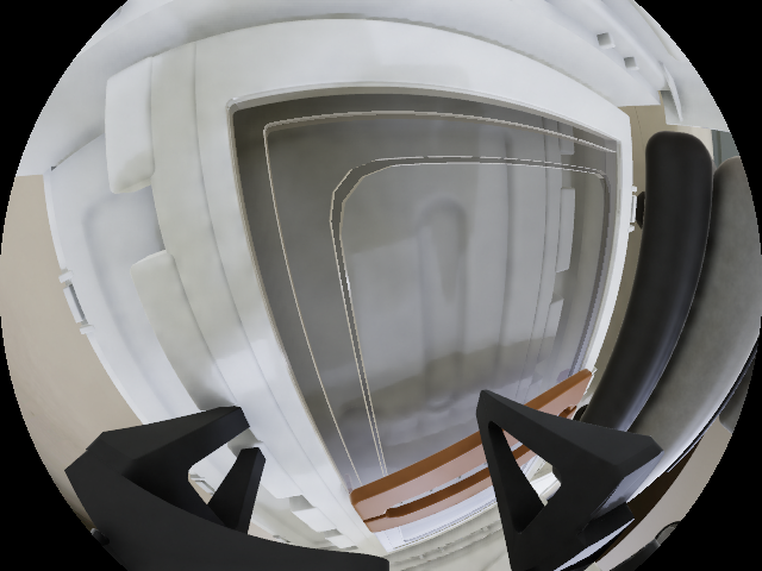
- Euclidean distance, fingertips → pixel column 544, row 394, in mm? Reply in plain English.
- Pixel column 544, row 394 sits 116 mm from the gripper's fingertips.
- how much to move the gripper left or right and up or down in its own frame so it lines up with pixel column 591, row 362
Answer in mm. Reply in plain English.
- To center pixel column 591, row 362 on the tool axis, the gripper moves 181 mm to the right and 30 mm down.
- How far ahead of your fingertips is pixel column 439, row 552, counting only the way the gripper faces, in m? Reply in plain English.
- Along where the gripper points, the separation between its tips and pixel column 439, row 552 is 0.037 m.
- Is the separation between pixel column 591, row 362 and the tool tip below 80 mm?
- no
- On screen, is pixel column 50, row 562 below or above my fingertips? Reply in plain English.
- In the frame, pixel column 50, row 562 is below the fingertips.
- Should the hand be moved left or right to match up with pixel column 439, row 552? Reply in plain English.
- Relative to the gripper, pixel column 439, row 552 is on the right.
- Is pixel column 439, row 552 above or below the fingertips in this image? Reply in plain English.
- In the image, pixel column 439, row 552 is below the fingertips.
